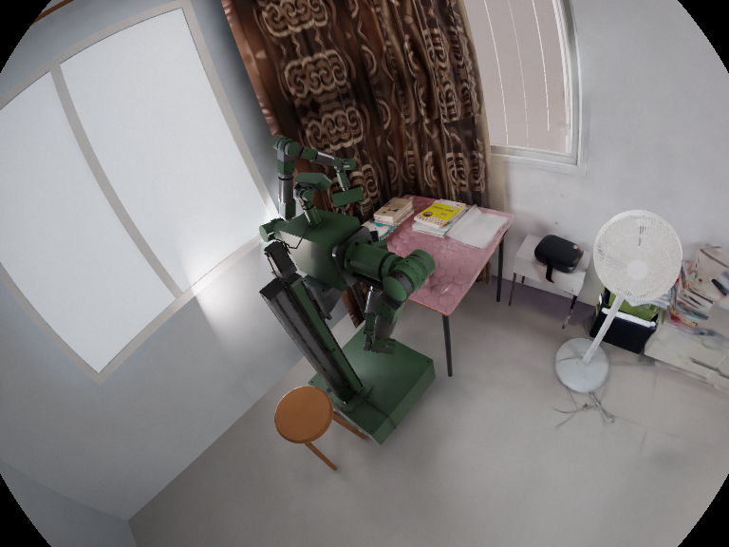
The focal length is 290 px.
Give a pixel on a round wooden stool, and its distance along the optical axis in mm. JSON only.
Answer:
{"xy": [315, 411], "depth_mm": 1181}

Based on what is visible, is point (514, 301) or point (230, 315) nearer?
point (230, 315)

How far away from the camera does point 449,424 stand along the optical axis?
1.371m

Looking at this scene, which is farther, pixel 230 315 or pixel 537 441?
pixel 230 315

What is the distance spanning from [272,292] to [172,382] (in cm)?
105.6

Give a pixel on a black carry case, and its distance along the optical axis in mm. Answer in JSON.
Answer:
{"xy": [570, 254], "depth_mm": 1288}

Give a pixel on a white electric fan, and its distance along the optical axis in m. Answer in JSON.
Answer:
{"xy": [573, 362], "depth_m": 1.318}

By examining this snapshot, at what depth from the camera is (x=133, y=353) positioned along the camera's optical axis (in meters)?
1.104

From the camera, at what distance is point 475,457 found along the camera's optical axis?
118.4cm

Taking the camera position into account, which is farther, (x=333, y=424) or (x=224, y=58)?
(x=333, y=424)

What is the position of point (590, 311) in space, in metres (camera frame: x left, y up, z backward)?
(-1.580, -0.268, -1.553)

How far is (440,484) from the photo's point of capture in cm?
112.7

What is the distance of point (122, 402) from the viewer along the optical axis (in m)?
1.075

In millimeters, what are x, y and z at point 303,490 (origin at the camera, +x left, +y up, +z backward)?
(341, -1210, -1255)

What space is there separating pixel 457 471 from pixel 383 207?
1573 millimetres

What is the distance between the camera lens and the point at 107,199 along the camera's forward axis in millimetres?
853

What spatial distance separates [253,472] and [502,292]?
2101mm

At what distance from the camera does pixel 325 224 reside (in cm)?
94.7

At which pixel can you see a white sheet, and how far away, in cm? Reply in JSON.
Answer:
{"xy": [474, 227], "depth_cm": 147.8}

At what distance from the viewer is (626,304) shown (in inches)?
43.91

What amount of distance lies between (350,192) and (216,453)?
1.893 metres
